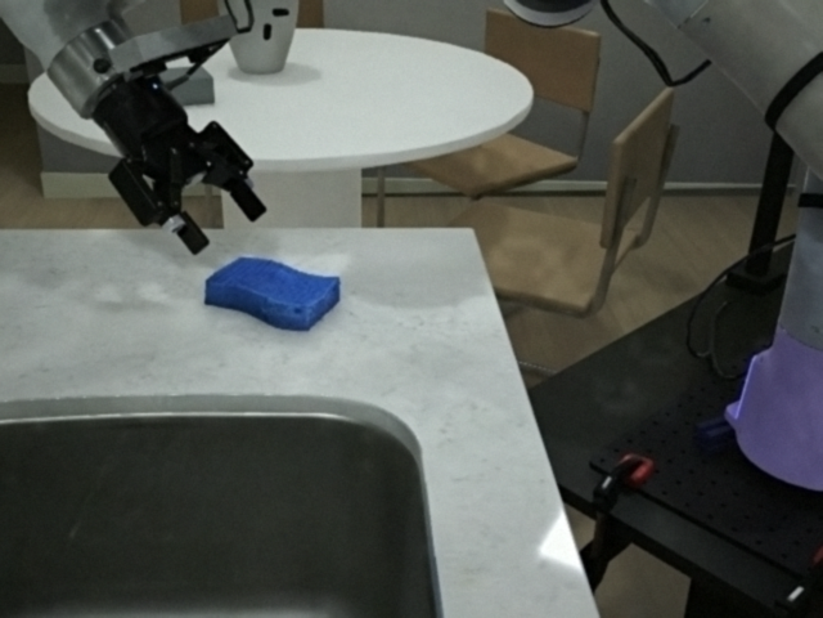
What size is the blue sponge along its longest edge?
I'd put the blue sponge at 12 cm.
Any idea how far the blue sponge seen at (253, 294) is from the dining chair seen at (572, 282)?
They're about 128 cm apart.
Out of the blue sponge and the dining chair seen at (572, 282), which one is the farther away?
The dining chair, I'd say.
